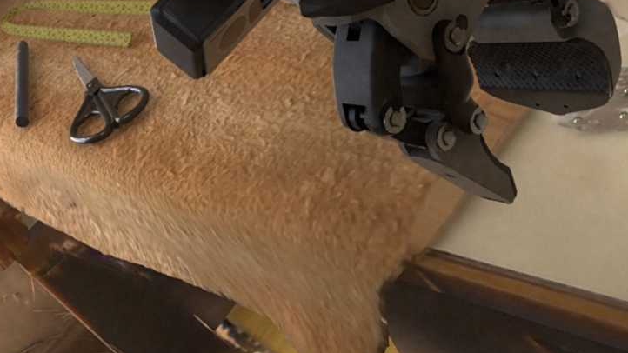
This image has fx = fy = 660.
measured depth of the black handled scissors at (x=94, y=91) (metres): 0.549
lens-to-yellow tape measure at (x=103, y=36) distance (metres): 0.635
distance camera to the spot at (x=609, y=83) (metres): 0.232
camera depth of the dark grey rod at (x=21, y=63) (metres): 0.652
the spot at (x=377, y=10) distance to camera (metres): 0.183
